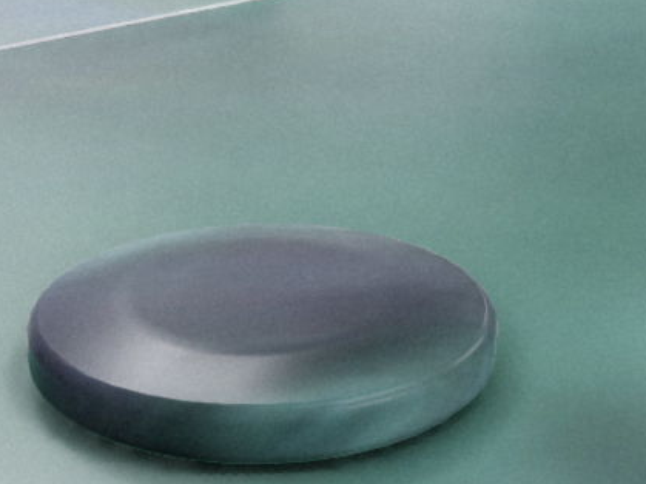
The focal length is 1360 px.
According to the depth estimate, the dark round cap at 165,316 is 19.6 cm from the camera.
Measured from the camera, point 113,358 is 18.6 cm away.
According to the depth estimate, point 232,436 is 17.5 cm from the camera.
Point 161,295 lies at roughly 20.3 cm from the camera.
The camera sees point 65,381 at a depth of 18.4 cm.
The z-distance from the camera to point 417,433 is 18.3 cm.
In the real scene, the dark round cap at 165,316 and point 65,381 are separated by 1.9 cm, point to point.
